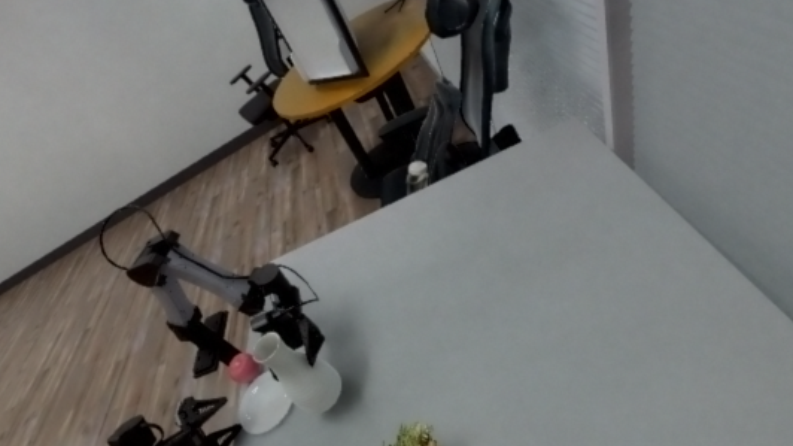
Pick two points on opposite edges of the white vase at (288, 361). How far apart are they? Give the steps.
Physical size: about 19.2 cm
Edges: (263, 336), (332, 404)
Size in the image = sqrt((332 - 263)^2 + (404 - 336)^2) = 97 px
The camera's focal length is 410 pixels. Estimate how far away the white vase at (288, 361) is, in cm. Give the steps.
Distance from the camera = focal length * physical size / size in the image = 410 * 19.2 / 97 = 81.2 cm
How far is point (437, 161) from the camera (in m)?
1.443
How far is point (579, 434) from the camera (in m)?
0.611
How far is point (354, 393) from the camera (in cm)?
85.3
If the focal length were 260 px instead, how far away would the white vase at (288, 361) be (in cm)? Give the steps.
Distance from the camera = focal length * physical size / size in the image = 260 * 19.2 / 97 = 51.5 cm
